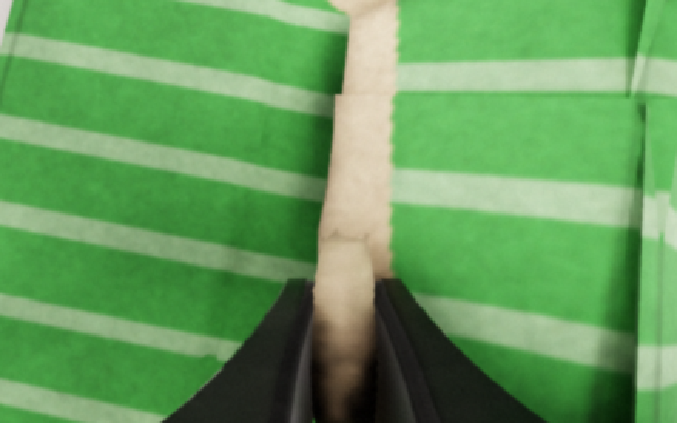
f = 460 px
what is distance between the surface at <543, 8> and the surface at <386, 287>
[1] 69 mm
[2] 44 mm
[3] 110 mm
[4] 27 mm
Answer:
[1]
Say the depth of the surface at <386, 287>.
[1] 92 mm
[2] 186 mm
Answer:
[1]
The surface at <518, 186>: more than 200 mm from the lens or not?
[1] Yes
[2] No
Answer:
[2]
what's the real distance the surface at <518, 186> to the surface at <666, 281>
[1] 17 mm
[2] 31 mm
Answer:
[2]
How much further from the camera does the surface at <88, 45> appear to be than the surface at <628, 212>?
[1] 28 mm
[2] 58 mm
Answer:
[2]
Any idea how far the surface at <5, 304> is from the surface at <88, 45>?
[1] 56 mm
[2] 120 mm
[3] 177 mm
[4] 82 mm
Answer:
[4]
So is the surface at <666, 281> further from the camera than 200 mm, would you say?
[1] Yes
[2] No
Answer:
[2]
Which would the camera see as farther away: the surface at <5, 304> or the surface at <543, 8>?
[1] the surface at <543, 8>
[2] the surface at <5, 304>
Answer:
[2]
